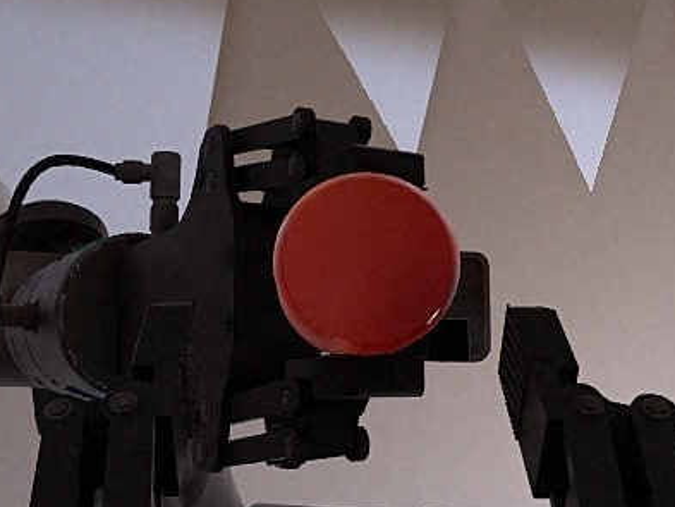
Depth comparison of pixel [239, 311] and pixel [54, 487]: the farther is pixel [239, 311].
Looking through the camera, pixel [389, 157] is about 193 millimetres away.
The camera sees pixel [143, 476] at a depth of 135 millimetres.
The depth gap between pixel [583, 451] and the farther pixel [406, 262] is 38 millimetres.
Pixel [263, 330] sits 234 millimetres from the camera.
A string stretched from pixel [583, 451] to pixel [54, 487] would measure 77 millimetres.
